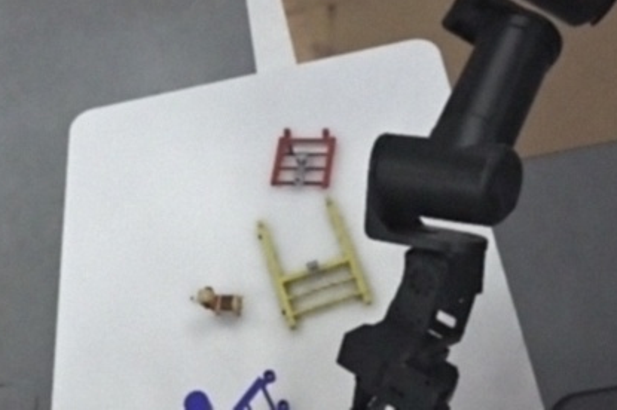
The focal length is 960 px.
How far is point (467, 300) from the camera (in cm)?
93.6
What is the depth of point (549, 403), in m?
1.87
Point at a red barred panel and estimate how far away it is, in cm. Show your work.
Position in the image: (301, 168)
Endpoints: (275, 155), (332, 158)
Size in pixels = sqrt((332 - 275)^2 + (158 - 155)^2) = 57 px
True size: about 8.5 cm
Depth = focal length * true size / size in pixels = 960 * 8.5 / 57 = 143.2 cm
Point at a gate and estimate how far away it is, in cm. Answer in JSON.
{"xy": [308, 272], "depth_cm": 126.7}
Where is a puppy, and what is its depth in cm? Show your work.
Position in the image: (219, 305)
Endpoints: (190, 298), (242, 309)
Size in pixels = sqrt((242 - 190)^2 + (309 - 298)^2) = 53 px
True size: about 6.9 cm
Depth = focal length * true size / size in pixels = 960 * 6.9 / 53 = 125.0 cm
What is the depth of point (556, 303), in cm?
199.2
